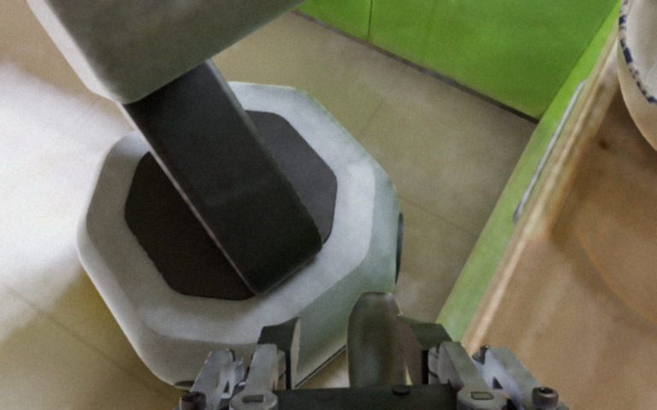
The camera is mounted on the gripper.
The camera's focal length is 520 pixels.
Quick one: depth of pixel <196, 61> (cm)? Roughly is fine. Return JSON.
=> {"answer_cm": 35}
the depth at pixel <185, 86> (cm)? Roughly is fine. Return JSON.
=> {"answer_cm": 66}
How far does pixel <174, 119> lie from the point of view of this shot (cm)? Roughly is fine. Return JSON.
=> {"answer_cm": 66}
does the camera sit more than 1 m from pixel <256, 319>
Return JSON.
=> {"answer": false}
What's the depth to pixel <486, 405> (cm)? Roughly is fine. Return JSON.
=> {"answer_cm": 11}
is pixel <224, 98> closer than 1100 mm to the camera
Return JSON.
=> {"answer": true}
